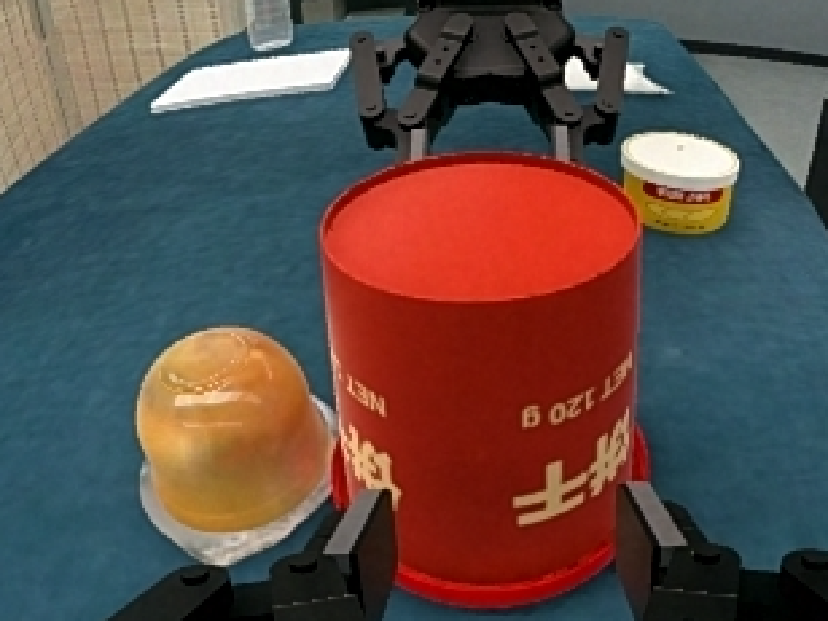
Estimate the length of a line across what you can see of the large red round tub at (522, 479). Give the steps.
Physical size ≈ 14.3 cm
Edge pixels: (479, 153), (479, 588)
Size in the image = 588 - 153 = 435 px
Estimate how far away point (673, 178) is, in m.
0.376
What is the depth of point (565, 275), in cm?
16.7
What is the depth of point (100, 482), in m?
0.251
